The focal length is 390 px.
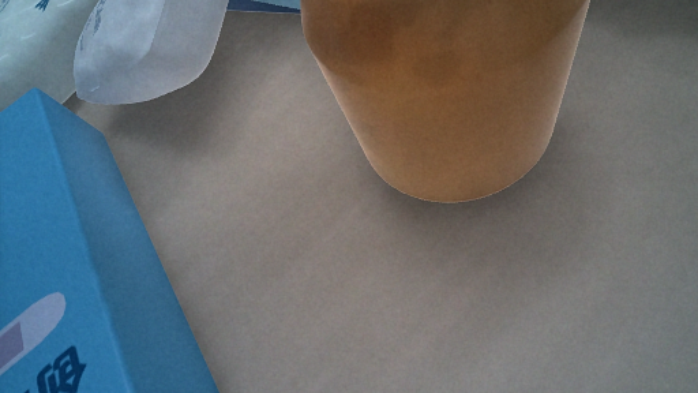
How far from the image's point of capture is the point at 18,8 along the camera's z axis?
9.37 inches

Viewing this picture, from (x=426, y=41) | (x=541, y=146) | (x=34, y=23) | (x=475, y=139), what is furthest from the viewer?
(x=34, y=23)

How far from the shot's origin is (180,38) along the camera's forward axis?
16.3 cm

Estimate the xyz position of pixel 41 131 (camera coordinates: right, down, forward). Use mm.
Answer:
(-133, -28, 168)

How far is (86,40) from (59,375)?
161mm

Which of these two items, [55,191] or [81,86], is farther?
[81,86]

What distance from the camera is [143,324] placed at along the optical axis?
4.92 inches

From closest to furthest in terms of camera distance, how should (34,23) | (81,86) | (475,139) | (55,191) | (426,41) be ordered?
1. (426,41)
2. (475,139)
3. (55,191)
4. (81,86)
5. (34,23)

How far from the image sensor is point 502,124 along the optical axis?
0.317ft

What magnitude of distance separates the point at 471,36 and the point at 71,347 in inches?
5.22

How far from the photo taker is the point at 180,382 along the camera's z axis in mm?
119

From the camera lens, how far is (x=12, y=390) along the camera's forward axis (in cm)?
11.1

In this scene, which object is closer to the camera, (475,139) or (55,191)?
(475,139)

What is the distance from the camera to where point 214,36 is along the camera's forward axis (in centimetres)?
18.3

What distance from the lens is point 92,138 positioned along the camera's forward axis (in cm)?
20.1

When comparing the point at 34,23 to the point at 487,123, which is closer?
the point at 487,123

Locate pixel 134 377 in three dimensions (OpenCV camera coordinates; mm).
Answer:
(-58, 49, 104)

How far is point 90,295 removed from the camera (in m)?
0.118

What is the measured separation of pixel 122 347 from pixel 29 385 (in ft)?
0.097

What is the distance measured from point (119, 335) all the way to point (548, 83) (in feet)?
0.436

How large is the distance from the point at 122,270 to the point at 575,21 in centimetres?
15.2

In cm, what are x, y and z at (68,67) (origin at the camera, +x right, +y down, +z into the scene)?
(-17.0, -7.8, 23.5)

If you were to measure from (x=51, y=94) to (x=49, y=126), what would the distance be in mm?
87
